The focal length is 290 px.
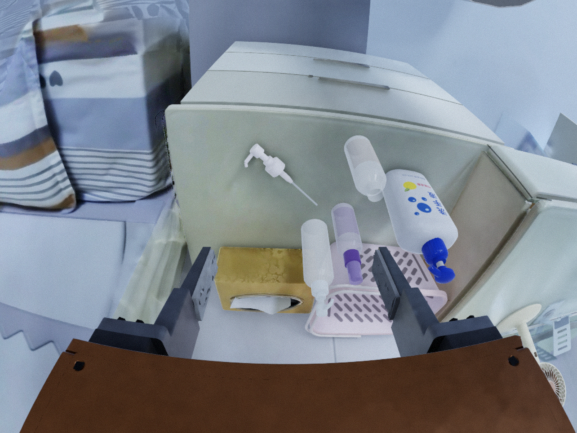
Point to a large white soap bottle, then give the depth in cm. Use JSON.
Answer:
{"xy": [412, 197], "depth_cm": 37.2}

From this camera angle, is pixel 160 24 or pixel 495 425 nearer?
pixel 495 425

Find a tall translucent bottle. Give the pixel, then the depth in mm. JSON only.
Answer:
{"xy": [320, 261], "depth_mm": 428}

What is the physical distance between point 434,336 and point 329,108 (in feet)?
1.214

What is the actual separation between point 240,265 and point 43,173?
48.2 centimetres

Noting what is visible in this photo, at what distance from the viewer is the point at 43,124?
43.4 cm

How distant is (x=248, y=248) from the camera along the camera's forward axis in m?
0.541

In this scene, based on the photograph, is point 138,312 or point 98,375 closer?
point 98,375

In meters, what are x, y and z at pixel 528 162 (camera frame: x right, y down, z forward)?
(0.383, -0.086, 0.357)

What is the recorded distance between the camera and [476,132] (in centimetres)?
43.0

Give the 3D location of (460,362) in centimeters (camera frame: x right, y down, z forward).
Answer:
(5.1, 4.4, 7.0)

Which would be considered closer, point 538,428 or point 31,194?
point 538,428

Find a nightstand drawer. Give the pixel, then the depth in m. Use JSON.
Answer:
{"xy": [247, 61], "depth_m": 0.574}

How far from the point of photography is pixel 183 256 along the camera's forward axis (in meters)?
0.522

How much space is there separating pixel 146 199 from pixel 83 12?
1.376 ft

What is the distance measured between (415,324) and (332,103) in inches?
15.00

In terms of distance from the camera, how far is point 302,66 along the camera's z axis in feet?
1.894

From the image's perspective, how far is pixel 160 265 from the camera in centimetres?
45.6

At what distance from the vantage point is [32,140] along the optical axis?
0.426 meters

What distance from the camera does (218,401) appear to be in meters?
0.064

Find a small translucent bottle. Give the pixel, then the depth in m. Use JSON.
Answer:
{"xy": [369, 181], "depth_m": 0.326}
